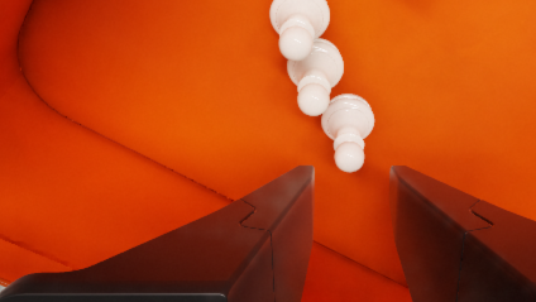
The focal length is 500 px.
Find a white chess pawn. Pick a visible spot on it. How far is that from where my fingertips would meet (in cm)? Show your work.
Where the fingertips would meet: pixel (351, 177), depth ≈ 13.1 cm
White chess pawn: pixel (350, 109), depth ≈ 14.5 cm
Ahead = object depth - fingertip depth = 14.5 - 13.1 = 1.4 cm
Right of the fingertips ≈ 0.0 cm
Down from the fingertips ≈ -1.7 cm
Straight-line distance = √(ahead² + right² + down²) = √(1.4² + 0.0² + (-1.7)²) = 2.2 cm
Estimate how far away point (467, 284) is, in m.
0.076
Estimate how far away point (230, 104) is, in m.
0.153
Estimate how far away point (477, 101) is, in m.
0.152
